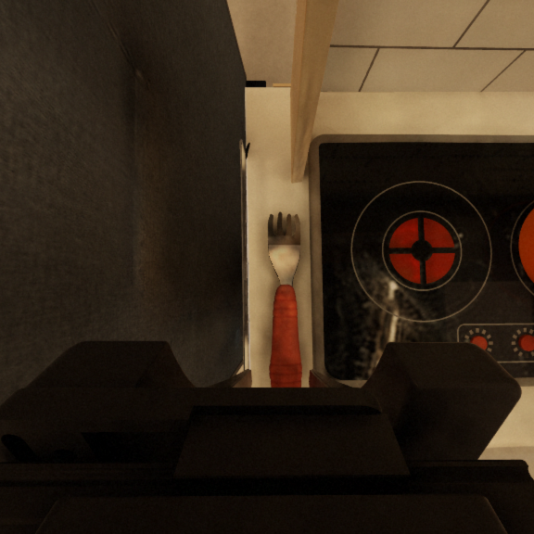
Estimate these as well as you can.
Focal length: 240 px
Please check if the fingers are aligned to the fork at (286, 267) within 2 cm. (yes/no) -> no
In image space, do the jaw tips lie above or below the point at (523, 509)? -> above
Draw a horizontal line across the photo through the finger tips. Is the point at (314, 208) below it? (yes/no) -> no
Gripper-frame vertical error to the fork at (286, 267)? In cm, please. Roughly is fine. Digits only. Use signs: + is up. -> 5
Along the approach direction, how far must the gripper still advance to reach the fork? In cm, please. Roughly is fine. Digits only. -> 5
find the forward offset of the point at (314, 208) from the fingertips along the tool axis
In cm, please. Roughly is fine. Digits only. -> 7
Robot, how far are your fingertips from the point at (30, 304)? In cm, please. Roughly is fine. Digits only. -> 17
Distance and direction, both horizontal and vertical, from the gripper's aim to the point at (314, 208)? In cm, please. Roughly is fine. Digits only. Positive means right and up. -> (3, 9)
